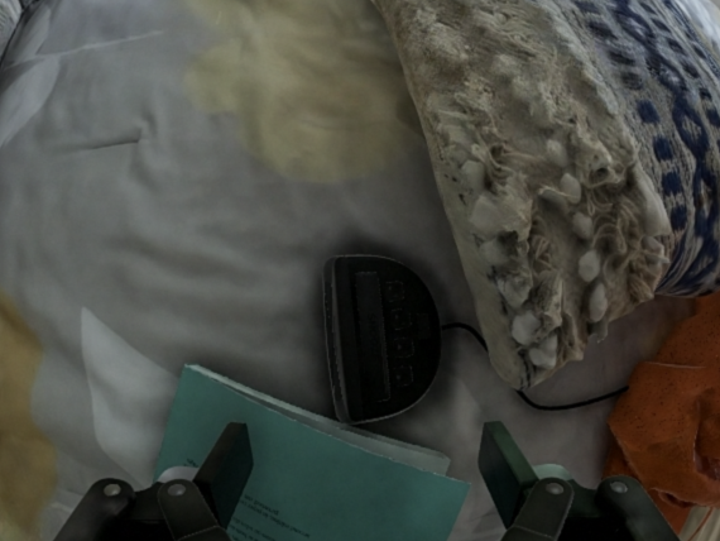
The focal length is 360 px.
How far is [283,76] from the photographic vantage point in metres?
0.256

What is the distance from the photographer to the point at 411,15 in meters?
0.190

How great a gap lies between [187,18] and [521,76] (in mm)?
320

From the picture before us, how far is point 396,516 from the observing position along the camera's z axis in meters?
0.134

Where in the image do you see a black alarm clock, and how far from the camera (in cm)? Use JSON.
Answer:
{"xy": [370, 367], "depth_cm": 18.0}

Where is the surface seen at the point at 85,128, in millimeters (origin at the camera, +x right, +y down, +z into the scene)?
(-242, -128, 235)

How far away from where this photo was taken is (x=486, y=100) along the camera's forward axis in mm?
155

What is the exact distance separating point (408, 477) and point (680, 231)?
20.4 centimetres

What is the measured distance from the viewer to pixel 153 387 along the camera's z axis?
0.637 feet

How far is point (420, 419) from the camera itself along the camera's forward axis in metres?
0.210

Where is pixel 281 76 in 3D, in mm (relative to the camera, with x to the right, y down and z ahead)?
(-63, -155, 254)

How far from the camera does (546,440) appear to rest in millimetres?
206

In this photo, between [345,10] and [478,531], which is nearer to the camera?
[478,531]

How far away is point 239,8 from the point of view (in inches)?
10.77

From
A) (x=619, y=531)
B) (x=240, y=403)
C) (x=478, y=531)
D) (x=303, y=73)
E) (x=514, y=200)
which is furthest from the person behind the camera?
(x=303, y=73)

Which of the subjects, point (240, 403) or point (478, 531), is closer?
point (240, 403)

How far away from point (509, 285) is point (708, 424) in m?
0.175

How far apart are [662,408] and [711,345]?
0.234ft
